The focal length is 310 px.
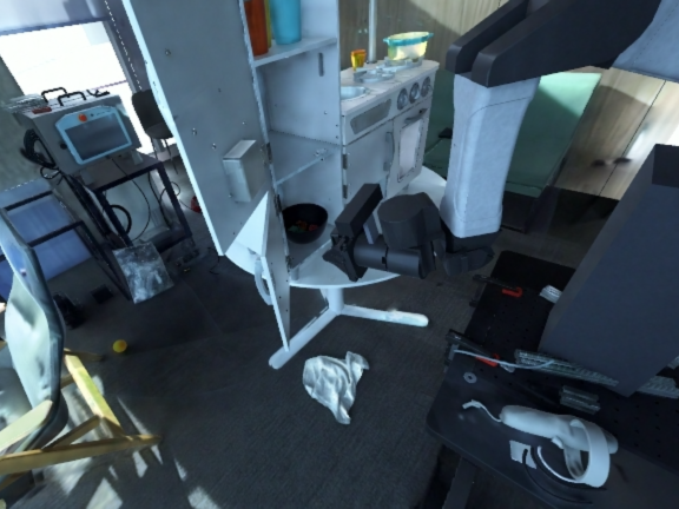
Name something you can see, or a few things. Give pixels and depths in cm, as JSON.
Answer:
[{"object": "black metal-frame stand", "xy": [134, 210], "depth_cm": 194.7}, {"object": "yellow pot", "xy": [399, 44], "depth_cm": 101.9}, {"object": "hand controller", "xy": [588, 435], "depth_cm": 51.6}, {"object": "white towel", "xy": [328, 371], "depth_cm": 147.1}]

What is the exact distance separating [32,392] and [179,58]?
3.799 feet

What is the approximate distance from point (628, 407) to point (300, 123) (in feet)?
3.062

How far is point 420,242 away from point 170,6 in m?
0.418

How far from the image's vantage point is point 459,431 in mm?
594

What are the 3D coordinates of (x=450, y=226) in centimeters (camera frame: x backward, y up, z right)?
(-42.6, 3.7, 14.0)

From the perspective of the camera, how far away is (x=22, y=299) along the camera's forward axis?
1.003 metres

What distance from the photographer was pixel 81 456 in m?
0.936

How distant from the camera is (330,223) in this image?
1037 mm

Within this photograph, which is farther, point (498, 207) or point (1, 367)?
point (1, 367)

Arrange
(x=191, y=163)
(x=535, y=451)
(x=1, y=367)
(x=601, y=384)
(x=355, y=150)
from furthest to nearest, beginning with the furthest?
(x=1, y=367), (x=355, y=150), (x=601, y=384), (x=535, y=451), (x=191, y=163)

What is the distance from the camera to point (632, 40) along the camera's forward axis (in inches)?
11.31

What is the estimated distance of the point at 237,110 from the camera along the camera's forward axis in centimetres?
50.6

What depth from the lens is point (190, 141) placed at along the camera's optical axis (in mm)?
392

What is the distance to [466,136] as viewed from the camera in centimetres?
34.9

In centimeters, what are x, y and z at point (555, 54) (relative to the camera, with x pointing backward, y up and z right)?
(-28.3, 16.6, 17.4)

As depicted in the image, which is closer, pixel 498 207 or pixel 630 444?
pixel 498 207

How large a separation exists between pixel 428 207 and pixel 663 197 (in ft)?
0.965
